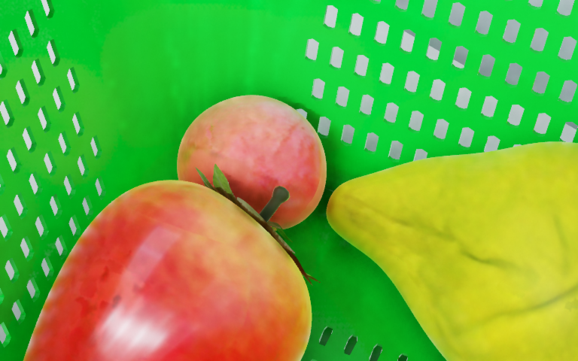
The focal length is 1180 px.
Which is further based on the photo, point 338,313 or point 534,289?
point 338,313

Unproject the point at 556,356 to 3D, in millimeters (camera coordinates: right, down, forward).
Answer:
(58, 38, 258)

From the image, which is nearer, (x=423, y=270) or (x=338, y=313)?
(x=423, y=270)

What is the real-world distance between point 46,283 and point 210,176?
50 mm

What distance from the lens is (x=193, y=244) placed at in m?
0.26

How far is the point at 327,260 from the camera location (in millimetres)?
332

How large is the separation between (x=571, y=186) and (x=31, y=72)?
127mm

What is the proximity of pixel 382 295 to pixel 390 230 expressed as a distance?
0.03 meters

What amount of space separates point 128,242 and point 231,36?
8.1cm

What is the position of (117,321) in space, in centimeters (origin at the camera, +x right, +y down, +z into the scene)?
(-3.8, 3.1, 25.9)

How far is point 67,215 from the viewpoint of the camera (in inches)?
11.92

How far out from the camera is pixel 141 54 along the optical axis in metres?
0.31

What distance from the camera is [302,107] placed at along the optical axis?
33.3 centimetres

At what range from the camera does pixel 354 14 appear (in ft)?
1.32

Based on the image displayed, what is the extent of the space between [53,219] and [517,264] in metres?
0.12

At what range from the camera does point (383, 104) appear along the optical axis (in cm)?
32.2

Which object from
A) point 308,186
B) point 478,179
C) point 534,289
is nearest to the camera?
point 534,289

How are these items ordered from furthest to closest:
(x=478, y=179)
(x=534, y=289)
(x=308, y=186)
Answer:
1. (x=308, y=186)
2. (x=478, y=179)
3. (x=534, y=289)

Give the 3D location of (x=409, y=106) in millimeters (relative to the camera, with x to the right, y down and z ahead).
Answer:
(33, -20, 319)

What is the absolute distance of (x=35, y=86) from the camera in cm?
27.7

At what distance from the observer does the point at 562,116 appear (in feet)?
1.00

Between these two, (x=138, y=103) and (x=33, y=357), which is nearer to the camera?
(x=33, y=357)
